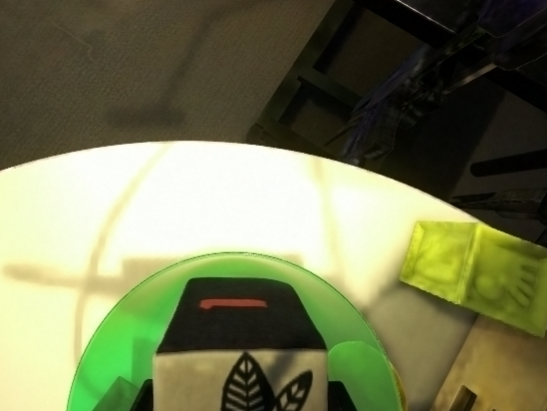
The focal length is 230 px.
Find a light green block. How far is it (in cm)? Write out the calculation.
Location: (499, 272)
Endpoints: (469, 309), (498, 230)
Span in pixels = sqrt((498 - 469)^2 + (309 - 230)^2) = 84 px
Physical span: about 5.3 cm
Depth = focal length * physical span / span in pixels = 230 * 5.3 / 84 = 14.5 cm
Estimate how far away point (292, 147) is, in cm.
83.6
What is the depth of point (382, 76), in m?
1.009
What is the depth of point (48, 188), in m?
0.196
